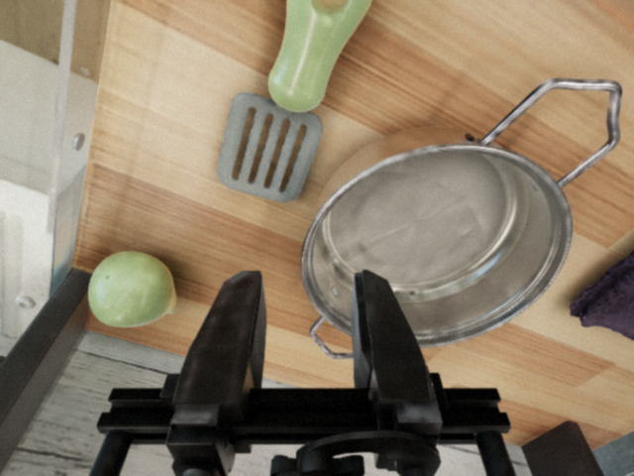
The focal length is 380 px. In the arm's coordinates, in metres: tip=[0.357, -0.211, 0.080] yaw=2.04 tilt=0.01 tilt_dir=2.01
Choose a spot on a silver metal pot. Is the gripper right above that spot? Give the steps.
Silver metal pot: at (506, 242)
Spot straight below the gripper: (309, 260)
Offset right in the picture ≈ 0.087 m
Offset up in the picture ≈ -0.010 m (measured parallel to the ground, though from here the point appears above the landing spot)
Picture right, in the arm's axes = (cos(yaw), sin(yaw)) = (cos(2.04), sin(2.04)) = (-0.452, 0.892)
Picture up, in the arm's axes = (-sin(yaw), cos(yaw)) = (-0.892, -0.452)
Move = offset right · picture right + offset up · picture up = 0.087 · (-0.452, 0.892) + (-0.010) · (-0.892, -0.452) = (-0.030, 0.082) m
Target = tip + move = (0.357, -0.211) + (-0.030, 0.082) = (0.327, -0.129) m
Length of the move = √((-0.030)² + 0.082²) = 0.087 m
Lined up (within 0.02 m)? 0.087 ≥ 0.02, so no
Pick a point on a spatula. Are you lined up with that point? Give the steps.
Spatula: at (316, 45)
Spot straight below the gripper: (309, 260)
Offset right in the picture ≈ 0.003 m
Offset up in the picture ≈ 0.072 m
Picture right, in the arm's axes = (cos(yaw), sin(yaw)) = (cos(2.04), sin(2.04)) = (-0.452, 0.892)
Picture up, in the arm's axes = (-sin(yaw), cos(yaw)) = (-0.892, -0.452)
Move = offset right · picture right + offset up · picture up = 0.003 · (-0.452, 0.892) + 0.072 · (-0.892, -0.452) = (-0.066, -0.030) m
Target = tip + move = (0.357, -0.211) + (-0.066, -0.030) = (0.291, -0.241) m
Length of the move = √((-0.066)² + (-0.030)²) = 0.072 m
Lined up (within 0.02 m)? 0.072 ≥ 0.02, so no
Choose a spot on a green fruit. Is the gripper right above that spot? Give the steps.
Green fruit: at (147, 285)
Spot straight below the gripper: (309, 260)
Offset right in the picture ≈ -0.066 m
Offset up in the picture ≈ -0.015 m
Picture right, in the arm's axes = (cos(yaw), sin(yaw)) = (cos(2.04), sin(2.04)) = (-0.452, 0.892)
Picture up, in the arm's axes = (-sin(yaw), cos(yaw)) = (-0.892, -0.452)
Move = offset right · picture right + offset up · picture up = -0.066 · (-0.452, 0.892) + (-0.015) · (-0.892, -0.452) = (0.043, -0.052) m
Target = tip + move = (0.357, -0.211) + (0.043, -0.052) = (0.400, -0.263) m
Length of the move = √(0.043² + (-0.052)²) = 0.067 m
Lined up (within 0.02 m)? 0.067 ≥ 0.02, so no
